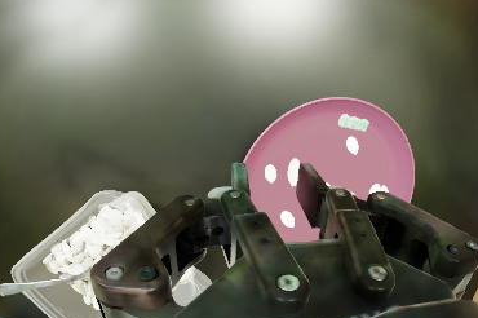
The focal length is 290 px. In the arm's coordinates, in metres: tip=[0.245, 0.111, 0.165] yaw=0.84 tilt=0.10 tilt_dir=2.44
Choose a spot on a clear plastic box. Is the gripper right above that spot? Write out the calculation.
Clear plastic box: at (136, 215)
Spot straight below the gripper: (254, 146)
Gap right in the image ≈ -0.091 m
Gap up in the image ≈ -0.042 m
Image right, in the arm's axes = (cos(yaw), sin(yaw)) = (cos(0.84), sin(0.84)) = (0.667, 0.745)
Image up, in the arm's axes = (-sin(yaw), cos(yaw)) = (-0.745, 0.667)
Move = gap right × image right + gap up × image up = -0.091 × (0.667, 0.745) + (-0.042) × (-0.745, 0.667) = (-0.029, -0.096) m
Target = tip + move = (0.245, 0.111) + (-0.029, -0.096) = (0.216, 0.015) m
Distance to move = √((-0.029)² + (-0.096)²) = 0.100 m
Lined up (within 0.02 m)? 0.100 ≥ 0.02, so no
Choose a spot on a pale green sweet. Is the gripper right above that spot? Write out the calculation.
Pale green sweet: at (363, 123)
Spot straight below the gripper: (254, 146)
Gap right in the image ≈ 0.104 m
Gap up in the image ≈ 0.022 m
Image right, in the arm's axes = (cos(yaw), sin(yaw)) = (cos(0.84), sin(0.84)) = (0.667, 0.745)
Image up, in the arm's axes = (-sin(yaw), cos(yaw)) = (-0.745, 0.667)
Move = gap right × image right + gap up × image up = 0.104 × (0.667, 0.745) + 0.022 × (-0.745, 0.667) = (0.053, 0.092) m
Target = tip + move = (0.245, 0.111) + (0.053, 0.092) = (0.298, 0.203) m
Distance to move = √(0.053² + 0.092²) = 0.106 m
Lined up (within 0.02 m)? 0.106 ≥ 0.02, so no
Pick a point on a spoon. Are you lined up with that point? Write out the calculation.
Spoon: at (8, 290)
Spot straight below the gripper: (254, 146)
Gap right in the image ≈ -0.245 m
Gap up in the image ≈ -0.139 m
Image right, in the arm's axes = (cos(yaw), sin(yaw)) = (cos(0.84), sin(0.84)) = (0.667, 0.745)
Image up, in the arm's axes = (-sin(yaw), cos(yaw)) = (-0.745, 0.667)
Move = gap right × image right + gap up × image up = -0.245 × (0.667, 0.745) + (-0.139) × (-0.745, 0.667) = (-0.060, -0.275) m
Target = tip + move = (0.245, 0.111) + (-0.060, -0.275) = (0.185, -0.164) m
Distance to move = √((-0.060)² + (-0.275)²) = 0.281 m
Lined up (within 0.02 m)? 0.281 ≥ 0.02, so no
